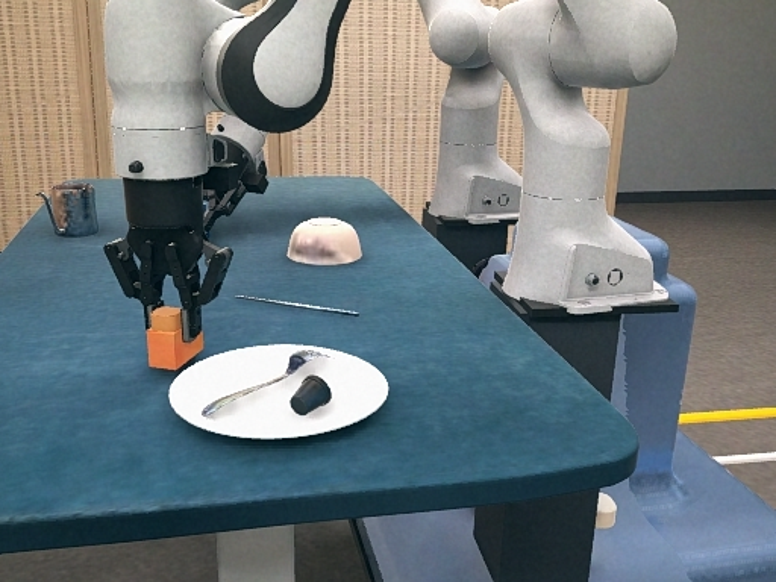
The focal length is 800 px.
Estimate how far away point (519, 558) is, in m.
1.160
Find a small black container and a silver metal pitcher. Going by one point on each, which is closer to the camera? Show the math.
Small black container: pixel (311, 388), depth ≈ 73.7 cm
Silver metal pitcher: pixel (71, 215), depth ≈ 132.5 cm
Comparison: 73.7 < 132.5
Closer: small black container
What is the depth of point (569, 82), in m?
1.002
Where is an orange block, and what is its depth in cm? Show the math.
Position in the image: (164, 341)
Opposite edges: (175, 308), (175, 369)
Size in pixels = 369 − 308 = 61 px
True size ≈ 6.3 cm
Depth = focal length × true size / size in pixels = 800 × 6.3 / 61 = 82.6 cm
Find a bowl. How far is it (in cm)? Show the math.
Position in the image: (326, 234)
Opposite edges: (289, 241), (359, 241)
Size in pixels = 359 − 289 = 70 px
True size ≈ 10.8 cm
Depth = focal length × true size / size in pixels = 800 × 10.8 / 70 = 123.4 cm
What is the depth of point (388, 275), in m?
1.182
